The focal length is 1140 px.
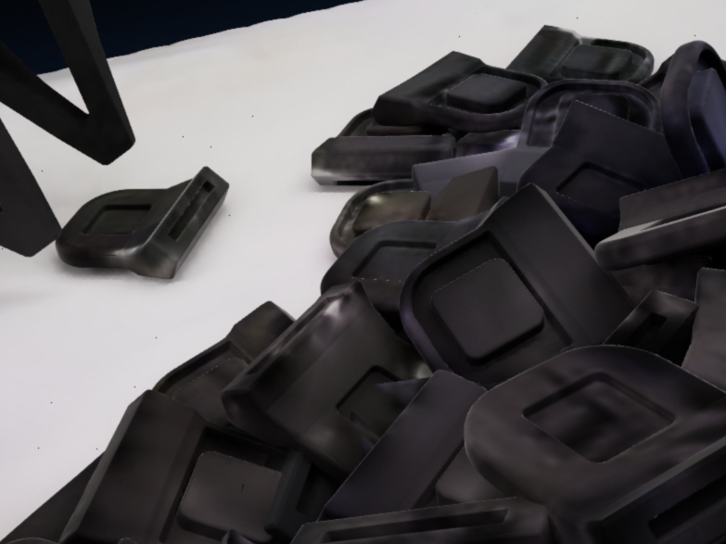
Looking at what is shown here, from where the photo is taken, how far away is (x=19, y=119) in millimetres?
426

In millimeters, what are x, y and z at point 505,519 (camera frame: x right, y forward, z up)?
(20, 158, -34)

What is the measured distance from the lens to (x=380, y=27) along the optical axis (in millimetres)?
447

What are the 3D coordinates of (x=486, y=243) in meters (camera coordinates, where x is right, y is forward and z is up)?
(0.027, 0.249, 0.006)

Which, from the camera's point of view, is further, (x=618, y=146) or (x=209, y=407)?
(x=618, y=146)

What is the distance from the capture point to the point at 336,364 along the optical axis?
0.236 m

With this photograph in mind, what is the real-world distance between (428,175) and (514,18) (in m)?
0.142

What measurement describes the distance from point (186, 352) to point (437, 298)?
7.5 cm

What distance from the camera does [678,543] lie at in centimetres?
14.7

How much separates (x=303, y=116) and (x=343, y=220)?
0.086 meters

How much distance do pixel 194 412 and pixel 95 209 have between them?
0.407 ft

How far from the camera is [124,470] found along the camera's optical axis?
0.214 m

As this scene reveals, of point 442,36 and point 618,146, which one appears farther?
point 442,36

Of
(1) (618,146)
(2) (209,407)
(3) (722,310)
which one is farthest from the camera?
(1) (618,146)

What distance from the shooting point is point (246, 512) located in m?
0.214

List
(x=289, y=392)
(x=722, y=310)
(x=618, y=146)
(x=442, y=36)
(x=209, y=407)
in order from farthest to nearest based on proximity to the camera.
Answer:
(x=442, y=36), (x=618, y=146), (x=209, y=407), (x=289, y=392), (x=722, y=310)

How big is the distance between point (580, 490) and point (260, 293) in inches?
6.16

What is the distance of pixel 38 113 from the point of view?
346 mm

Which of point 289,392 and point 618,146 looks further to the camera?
point 618,146

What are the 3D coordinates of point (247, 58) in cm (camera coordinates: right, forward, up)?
(-4.5, 44.1, 8.3)

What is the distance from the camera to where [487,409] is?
0.176 metres

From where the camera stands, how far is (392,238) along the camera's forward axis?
28.3 cm

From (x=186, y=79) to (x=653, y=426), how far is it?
0.982ft
